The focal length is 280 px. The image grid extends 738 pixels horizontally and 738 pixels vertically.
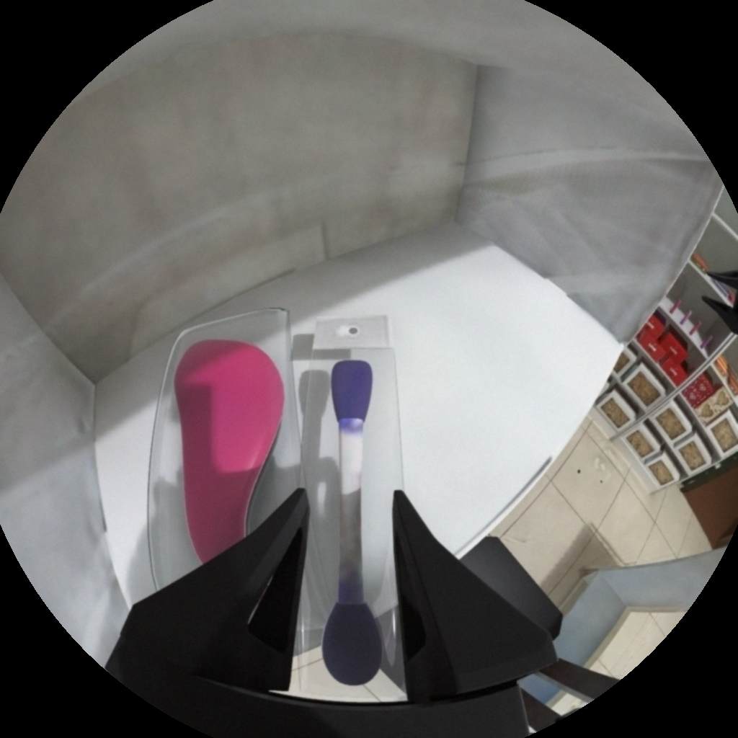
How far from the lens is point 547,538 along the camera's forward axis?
0.939m

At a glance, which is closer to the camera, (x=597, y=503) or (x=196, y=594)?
(x=196, y=594)

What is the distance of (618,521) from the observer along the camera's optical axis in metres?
0.904

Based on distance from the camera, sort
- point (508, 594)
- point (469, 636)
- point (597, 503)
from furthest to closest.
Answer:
point (597, 503), point (508, 594), point (469, 636)

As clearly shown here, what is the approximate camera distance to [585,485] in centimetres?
106.2

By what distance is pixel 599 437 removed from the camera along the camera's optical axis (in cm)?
120.9

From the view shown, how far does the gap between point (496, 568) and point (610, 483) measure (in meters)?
0.984

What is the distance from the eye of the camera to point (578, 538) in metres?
0.905

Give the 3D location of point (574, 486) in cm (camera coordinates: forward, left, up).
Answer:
(106.8, -106.9, -61.4)

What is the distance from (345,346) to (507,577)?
1033 millimetres

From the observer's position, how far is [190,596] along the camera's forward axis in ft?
0.108

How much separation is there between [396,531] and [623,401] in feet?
5.555

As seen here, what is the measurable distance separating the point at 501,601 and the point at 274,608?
0.071m

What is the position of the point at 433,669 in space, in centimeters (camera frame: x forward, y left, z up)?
(2.9, -1.2, -5.7)

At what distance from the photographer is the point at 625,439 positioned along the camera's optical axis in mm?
1067

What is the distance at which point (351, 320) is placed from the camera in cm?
15.9

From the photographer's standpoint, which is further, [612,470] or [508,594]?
[612,470]
